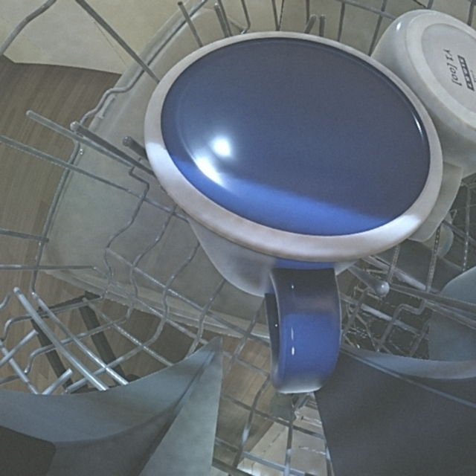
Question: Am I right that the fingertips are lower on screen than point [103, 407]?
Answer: No.

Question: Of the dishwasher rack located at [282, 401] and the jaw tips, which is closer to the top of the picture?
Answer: The jaw tips are closer to the top edge than the dishwasher rack located at [282, 401].

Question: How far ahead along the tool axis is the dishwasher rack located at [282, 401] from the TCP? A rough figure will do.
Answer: 2 centimetres.

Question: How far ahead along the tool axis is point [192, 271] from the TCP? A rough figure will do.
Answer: 20 centimetres.

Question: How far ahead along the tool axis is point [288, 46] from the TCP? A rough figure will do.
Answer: 3 centimetres.

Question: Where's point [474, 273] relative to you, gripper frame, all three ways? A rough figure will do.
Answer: 12 centimetres right / 3 centimetres up / 1 centimetre forward.

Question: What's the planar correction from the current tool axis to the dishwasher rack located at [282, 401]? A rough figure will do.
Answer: 3 centimetres right / 12 centimetres down.

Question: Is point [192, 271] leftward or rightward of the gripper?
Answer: Left.

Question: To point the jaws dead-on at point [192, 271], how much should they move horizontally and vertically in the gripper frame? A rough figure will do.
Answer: The sideways and vertical offset from the gripper's axis to point [192, 271] is 7 centimetres left and 11 centimetres down.

